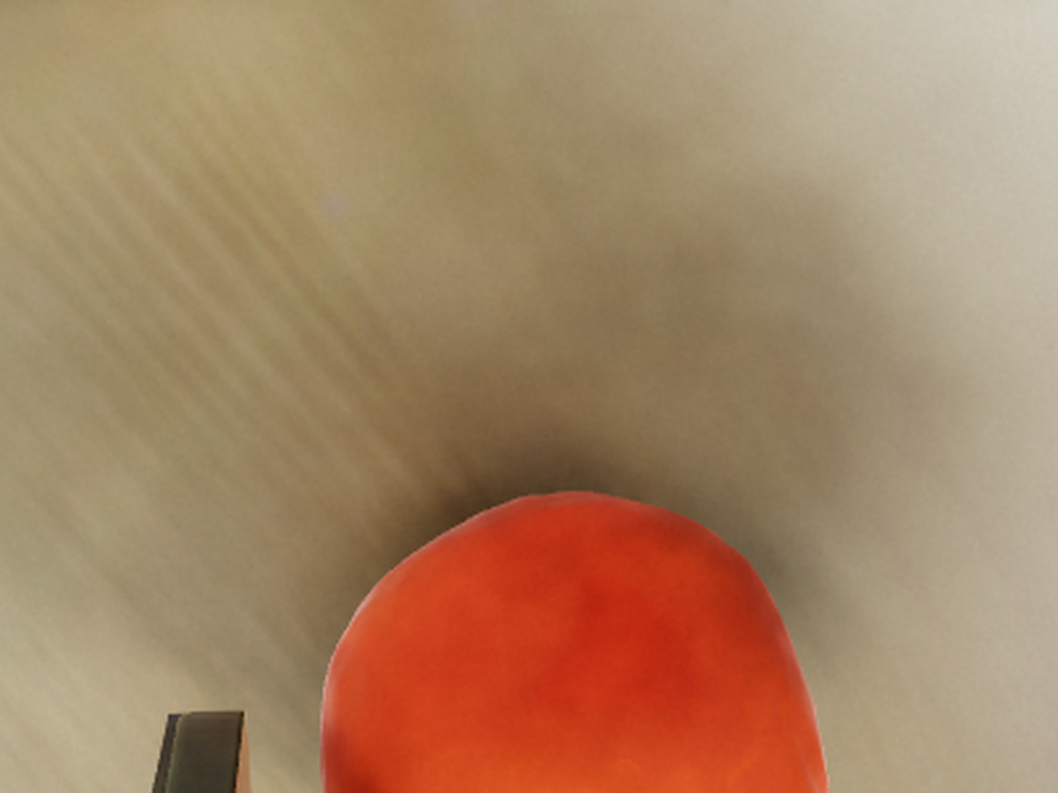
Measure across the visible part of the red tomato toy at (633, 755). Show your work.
Actual size: about 4.9 cm
Opposite edges: (320, 726), (826, 774)
Size in the image = sqrt((826 - 320)^2 + (774 - 726)^2) = 508 px
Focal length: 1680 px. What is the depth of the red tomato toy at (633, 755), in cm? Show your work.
Distance = focal length * actual size / size in the image = 1680 * 4.9 / 508 = 16.2 cm
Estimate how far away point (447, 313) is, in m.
0.177
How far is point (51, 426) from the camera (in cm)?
18.1
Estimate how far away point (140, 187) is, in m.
0.169
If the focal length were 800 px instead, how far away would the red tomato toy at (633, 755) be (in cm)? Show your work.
Distance = focal length * actual size / size in the image = 800 * 4.9 / 508 = 7.7 cm
